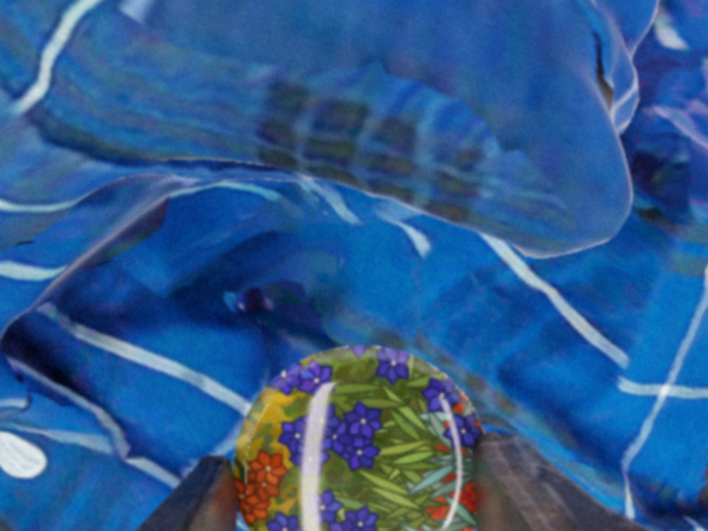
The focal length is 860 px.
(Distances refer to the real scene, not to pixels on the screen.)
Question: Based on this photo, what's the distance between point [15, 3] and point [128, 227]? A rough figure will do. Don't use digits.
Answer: Seven centimetres.

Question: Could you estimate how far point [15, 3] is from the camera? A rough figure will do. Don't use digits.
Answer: Seventeen centimetres.

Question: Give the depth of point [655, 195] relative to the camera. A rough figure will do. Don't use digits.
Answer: Twenty-four centimetres.

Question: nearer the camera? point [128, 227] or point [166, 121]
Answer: Point [166, 121].

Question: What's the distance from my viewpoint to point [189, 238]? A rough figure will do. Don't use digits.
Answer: Twenty-five centimetres.

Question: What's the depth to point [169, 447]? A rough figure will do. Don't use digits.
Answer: Twenty-three centimetres.

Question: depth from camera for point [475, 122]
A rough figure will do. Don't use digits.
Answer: Seventeen centimetres.

